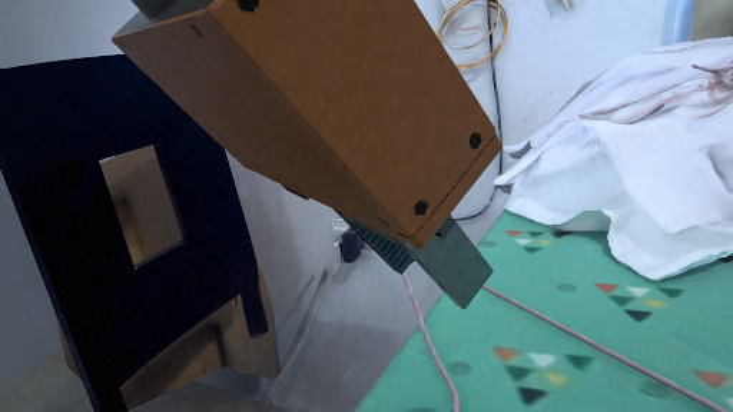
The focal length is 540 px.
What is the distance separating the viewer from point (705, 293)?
408mm

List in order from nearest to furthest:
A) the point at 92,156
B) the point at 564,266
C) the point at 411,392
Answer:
the point at 411,392 → the point at 564,266 → the point at 92,156

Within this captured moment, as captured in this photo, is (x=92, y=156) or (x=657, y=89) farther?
(x=92, y=156)

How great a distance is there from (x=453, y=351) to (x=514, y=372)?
0.045m

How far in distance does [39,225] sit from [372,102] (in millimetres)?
726

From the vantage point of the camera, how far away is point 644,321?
0.380 metres

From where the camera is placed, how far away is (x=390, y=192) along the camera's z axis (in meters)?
0.148

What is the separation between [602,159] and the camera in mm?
568

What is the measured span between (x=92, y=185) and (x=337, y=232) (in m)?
0.627

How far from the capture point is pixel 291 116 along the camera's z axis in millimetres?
135

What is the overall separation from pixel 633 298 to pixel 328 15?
374 millimetres

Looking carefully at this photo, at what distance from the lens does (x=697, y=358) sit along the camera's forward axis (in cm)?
33.5

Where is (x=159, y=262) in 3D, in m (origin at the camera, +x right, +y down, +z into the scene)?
(-0.351, 0.096, 0.911)

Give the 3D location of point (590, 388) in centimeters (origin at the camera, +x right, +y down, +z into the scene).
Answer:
(13.2, 10.8, 31.7)

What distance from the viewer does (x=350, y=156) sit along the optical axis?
0.139m

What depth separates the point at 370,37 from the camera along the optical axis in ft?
0.440
